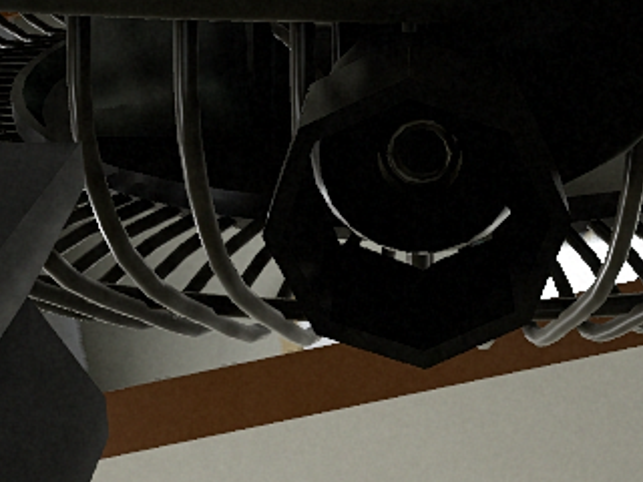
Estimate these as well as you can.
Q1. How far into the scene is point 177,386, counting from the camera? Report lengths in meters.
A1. Approximately 1.961 m.

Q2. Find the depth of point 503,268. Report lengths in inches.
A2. Approximately 4.6 in.

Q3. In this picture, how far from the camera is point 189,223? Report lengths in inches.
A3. Approximately 8.6 in.

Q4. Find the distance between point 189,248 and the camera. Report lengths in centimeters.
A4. Approximately 20.9 cm.

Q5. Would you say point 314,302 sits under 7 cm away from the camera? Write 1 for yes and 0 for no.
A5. 0

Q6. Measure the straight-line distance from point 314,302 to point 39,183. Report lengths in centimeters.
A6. Approximately 2.6 cm.

